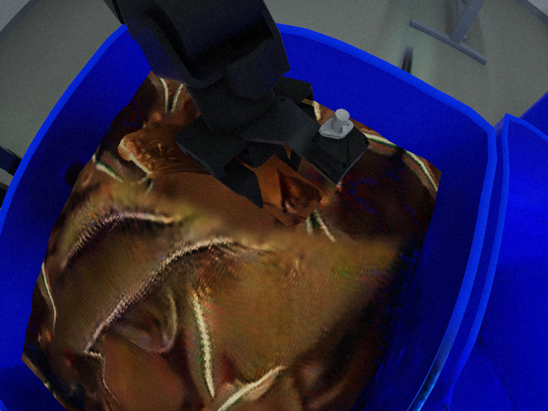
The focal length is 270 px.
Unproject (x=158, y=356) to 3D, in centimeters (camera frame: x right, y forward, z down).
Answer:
(-15.0, 29.2, 19.6)

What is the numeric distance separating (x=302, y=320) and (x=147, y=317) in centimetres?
19.5

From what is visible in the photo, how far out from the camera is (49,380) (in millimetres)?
265

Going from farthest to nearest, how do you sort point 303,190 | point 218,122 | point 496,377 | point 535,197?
point 496,377
point 535,197
point 303,190
point 218,122

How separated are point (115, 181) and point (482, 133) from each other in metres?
0.506

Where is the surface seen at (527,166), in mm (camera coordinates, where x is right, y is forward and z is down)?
(432, 315, -67)

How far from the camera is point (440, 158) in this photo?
0.347m

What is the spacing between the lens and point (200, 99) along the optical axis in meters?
0.163

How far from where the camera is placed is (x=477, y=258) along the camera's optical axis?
8.07 inches

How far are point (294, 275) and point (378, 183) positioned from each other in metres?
0.166

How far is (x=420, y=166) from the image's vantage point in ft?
1.157

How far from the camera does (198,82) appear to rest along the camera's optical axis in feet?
0.445

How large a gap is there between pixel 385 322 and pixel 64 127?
0.520 meters

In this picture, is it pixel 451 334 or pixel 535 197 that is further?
pixel 535 197

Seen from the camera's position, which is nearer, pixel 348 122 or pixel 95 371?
pixel 348 122

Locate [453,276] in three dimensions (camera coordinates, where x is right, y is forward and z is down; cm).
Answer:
(18.6, 23.3, 7.4)

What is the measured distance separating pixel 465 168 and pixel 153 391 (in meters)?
0.511

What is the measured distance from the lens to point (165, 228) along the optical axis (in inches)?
13.23

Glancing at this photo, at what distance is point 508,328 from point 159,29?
41.12 inches

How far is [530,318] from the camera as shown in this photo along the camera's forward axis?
1.636 feet

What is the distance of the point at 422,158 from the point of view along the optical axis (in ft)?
1.173

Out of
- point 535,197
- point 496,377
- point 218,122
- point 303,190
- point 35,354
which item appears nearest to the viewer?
point 218,122

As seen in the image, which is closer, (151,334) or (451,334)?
(451,334)
